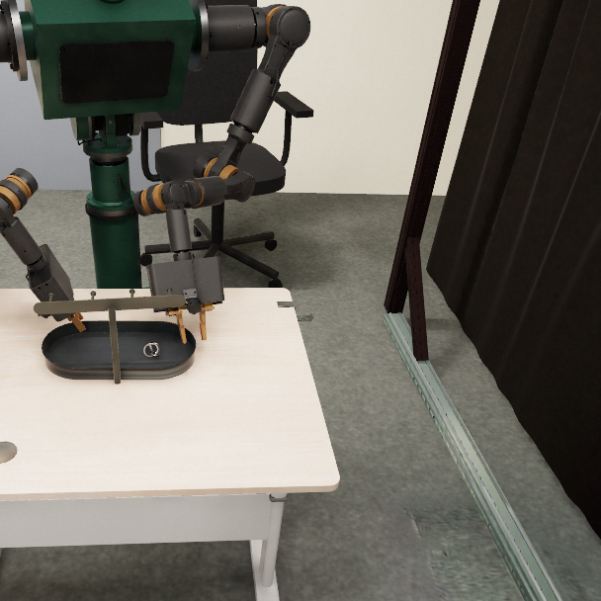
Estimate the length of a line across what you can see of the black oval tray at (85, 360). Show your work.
Actual size ≈ 29.5 cm
Edges: (43, 340), (191, 333)
Apparent size = √((191 − 43)² + (340 − 333)²) = 148 px
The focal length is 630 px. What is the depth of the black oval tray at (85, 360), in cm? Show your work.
Depth = focal length × actual size / apparent size = 630 × 29.5 / 148 = 125.6 cm
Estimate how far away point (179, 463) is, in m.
1.038
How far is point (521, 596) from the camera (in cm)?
157.7
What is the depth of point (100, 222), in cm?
167.0
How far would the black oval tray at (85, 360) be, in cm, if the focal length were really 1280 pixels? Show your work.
Depth = focal length × actual size / apparent size = 1280 × 29.5 / 148 = 255.1 cm
